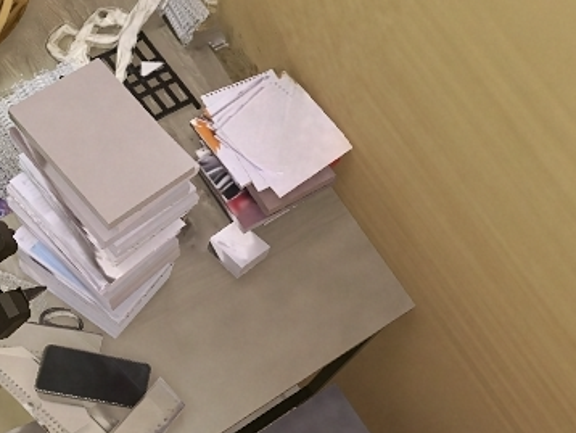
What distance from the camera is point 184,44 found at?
1.661 m

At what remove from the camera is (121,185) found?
3.535 feet

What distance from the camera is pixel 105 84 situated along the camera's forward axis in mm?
1133

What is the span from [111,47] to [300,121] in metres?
0.423

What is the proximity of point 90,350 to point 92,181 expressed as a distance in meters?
0.412

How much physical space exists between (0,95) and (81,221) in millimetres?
544

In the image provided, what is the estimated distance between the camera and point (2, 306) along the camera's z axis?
3.394ft

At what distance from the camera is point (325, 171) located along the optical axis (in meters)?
1.474

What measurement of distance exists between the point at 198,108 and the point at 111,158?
0.556 meters

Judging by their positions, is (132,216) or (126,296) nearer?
(132,216)

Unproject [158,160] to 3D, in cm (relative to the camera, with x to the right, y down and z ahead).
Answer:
(-16.9, -7.2, 110.2)

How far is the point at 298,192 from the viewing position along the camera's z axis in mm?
1444

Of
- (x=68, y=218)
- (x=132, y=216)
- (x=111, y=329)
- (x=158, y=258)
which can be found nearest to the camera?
(x=132, y=216)

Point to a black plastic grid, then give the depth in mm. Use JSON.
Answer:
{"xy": [163, 82], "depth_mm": 1636}

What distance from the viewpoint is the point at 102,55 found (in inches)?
64.25

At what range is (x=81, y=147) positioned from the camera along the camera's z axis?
108.9cm

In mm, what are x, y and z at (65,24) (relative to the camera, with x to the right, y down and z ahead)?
(-423, -363, 1638)

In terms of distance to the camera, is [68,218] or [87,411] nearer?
[68,218]

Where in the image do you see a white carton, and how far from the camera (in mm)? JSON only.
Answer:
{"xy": [229, 248], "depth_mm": 1465}

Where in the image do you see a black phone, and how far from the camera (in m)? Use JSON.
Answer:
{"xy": [74, 377], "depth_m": 1.345}
